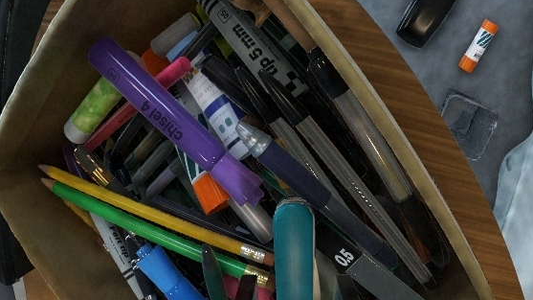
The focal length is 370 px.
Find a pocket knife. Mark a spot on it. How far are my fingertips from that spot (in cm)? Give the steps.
Where the fingertips would meet: at (294, 292), depth ≈ 16.7 cm
Pocket knife: at (299, 230), depth ≈ 16.6 cm
Forward = object depth - fingertip depth = 16.6 - 16.7 = -0.1 cm
Right of the fingertips ≈ 0.2 cm
Down from the fingertips ≈ -2.9 cm
Straight-line distance = sqrt(forward^2 + right^2 + down^2) = sqrt((-0.1)^2 + 0.2^2 + (-2.9)^2) = 2.9 cm
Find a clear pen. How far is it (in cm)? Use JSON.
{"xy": [413, 263], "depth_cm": 17.7}
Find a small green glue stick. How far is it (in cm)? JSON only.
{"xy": [74, 127], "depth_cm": 20.2}
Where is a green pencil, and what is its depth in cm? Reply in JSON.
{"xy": [175, 242], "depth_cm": 19.5}
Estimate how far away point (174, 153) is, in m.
0.22
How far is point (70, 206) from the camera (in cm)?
21.5
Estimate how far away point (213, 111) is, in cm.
18.3
